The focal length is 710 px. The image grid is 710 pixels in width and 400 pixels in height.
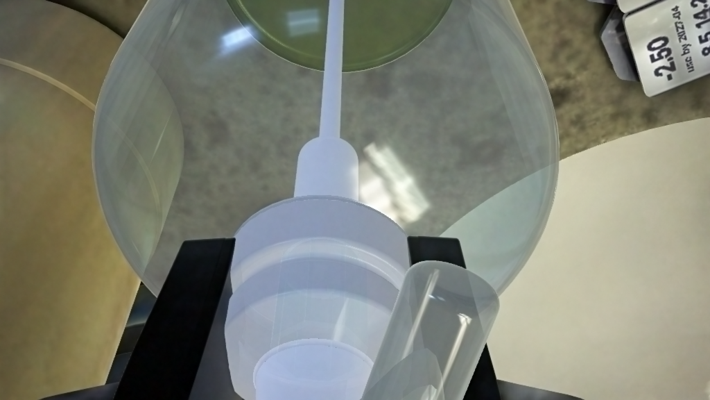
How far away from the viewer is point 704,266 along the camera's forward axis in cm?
48.4

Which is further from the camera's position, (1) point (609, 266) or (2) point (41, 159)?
(1) point (609, 266)

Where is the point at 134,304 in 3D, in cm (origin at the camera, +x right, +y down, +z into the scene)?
(-8.4, 4.0, 27.0)

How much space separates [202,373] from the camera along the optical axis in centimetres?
7.0

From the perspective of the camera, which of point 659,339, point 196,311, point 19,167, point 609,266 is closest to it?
point 196,311

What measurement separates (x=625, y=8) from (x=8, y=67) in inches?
6.47

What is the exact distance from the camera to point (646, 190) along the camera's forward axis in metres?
0.442

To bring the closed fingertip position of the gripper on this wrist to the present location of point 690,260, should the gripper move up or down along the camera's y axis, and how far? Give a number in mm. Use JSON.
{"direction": "down", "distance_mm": 27}

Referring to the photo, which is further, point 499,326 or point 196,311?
point 499,326

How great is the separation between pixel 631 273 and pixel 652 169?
0.287 feet

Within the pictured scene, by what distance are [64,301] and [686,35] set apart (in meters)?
0.178

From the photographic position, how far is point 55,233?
0.500 ft

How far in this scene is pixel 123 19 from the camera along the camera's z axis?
21.4cm

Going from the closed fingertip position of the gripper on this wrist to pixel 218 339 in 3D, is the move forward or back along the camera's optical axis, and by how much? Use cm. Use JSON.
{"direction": "back", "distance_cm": 1.9}

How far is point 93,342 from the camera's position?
156mm

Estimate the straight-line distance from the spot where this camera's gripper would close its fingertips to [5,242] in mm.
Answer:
79

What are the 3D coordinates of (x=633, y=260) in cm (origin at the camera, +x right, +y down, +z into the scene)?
(18.9, 4.1, 47.7)

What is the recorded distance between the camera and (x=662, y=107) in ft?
0.761

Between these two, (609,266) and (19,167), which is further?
(609,266)

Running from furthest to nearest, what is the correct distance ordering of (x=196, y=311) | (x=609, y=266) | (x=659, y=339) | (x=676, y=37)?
1. (x=659, y=339)
2. (x=609, y=266)
3. (x=676, y=37)
4. (x=196, y=311)

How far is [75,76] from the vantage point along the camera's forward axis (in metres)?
0.185

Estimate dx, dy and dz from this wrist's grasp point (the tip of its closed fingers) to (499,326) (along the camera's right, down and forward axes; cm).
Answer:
(10.4, 7.4, 39.0)

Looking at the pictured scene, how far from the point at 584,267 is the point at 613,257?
0.020 meters

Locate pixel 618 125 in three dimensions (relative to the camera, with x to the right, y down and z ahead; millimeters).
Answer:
(88, -25, 236)

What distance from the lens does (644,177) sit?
435 millimetres

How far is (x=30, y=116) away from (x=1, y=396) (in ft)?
0.231

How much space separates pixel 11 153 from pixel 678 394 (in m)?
0.519
